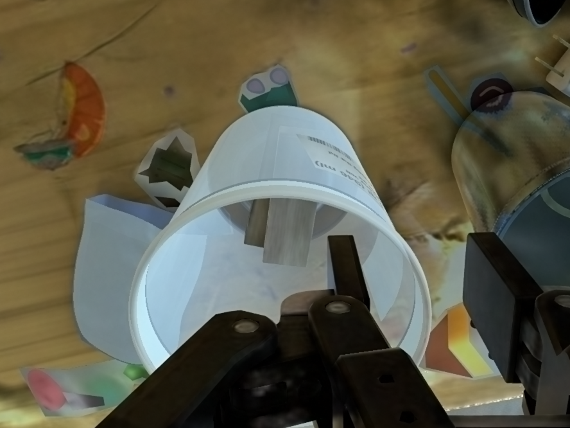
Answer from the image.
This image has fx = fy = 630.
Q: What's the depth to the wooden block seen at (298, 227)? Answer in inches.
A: 13.2 inches
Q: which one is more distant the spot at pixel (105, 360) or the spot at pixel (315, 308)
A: the spot at pixel (105, 360)
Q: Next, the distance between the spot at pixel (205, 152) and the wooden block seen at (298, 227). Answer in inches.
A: 2.7 inches
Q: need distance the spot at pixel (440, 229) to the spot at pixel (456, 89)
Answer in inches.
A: 3.3 inches
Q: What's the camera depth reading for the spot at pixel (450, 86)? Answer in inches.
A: 13.1 inches
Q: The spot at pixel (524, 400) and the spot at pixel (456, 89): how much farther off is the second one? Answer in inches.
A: 8.0 inches
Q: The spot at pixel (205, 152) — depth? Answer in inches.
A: 13.8 inches
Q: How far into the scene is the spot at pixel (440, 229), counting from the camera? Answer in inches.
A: 14.7 inches
